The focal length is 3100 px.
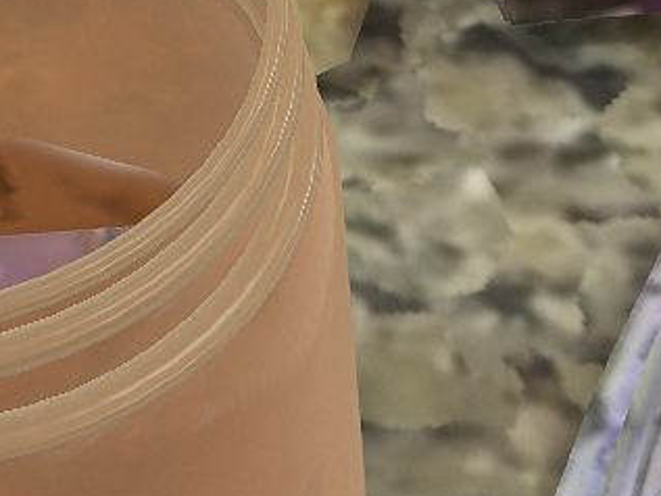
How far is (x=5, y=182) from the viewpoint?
1.185 feet

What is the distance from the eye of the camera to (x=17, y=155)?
14.31 inches

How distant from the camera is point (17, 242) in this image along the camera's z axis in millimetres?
350

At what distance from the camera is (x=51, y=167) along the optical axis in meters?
0.362

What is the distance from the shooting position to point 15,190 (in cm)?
36.0
